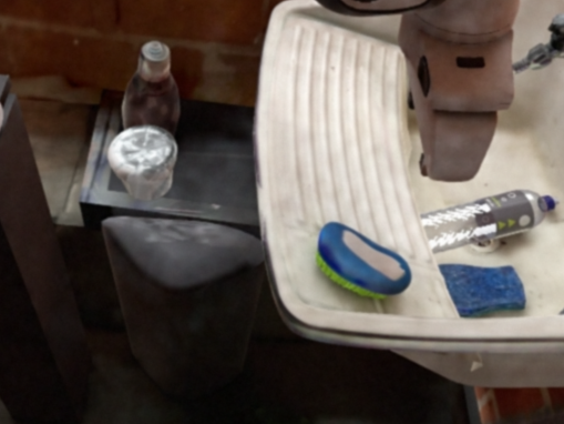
What would you say the width of the blue scrub brush is? (Unit: cm) A rough figure will do. Write numbers in words.
Six centimetres
Next, the distance between the clear detergent bottle at [464, 216] and the dark reddish-brown bottle at [143, 96]. (Unit: cm) A rough figure will do. Write numbers in words.
Fifty-three centimetres
Whats the length of the blue scrub brush
(Unit: cm) A rough figure will do. Write numbers in words.
Ten centimetres
Pick the nearer of the blue scrub brush and the dark reddish-brown bottle at [143, 96].
The blue scrub brush
